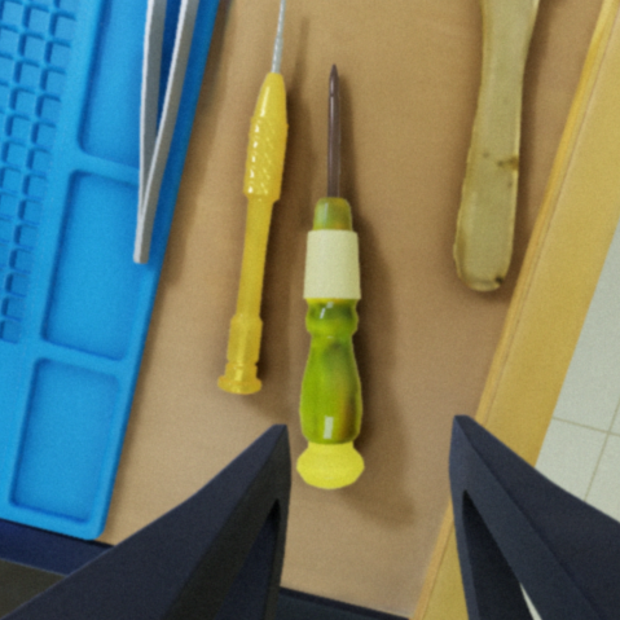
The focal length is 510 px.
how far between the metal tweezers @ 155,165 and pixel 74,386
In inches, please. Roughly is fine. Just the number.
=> 3
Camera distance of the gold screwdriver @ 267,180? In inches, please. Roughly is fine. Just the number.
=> 6
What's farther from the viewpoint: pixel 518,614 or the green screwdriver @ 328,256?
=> green screwdriver @ 328,256
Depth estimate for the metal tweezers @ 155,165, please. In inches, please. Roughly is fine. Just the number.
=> 6
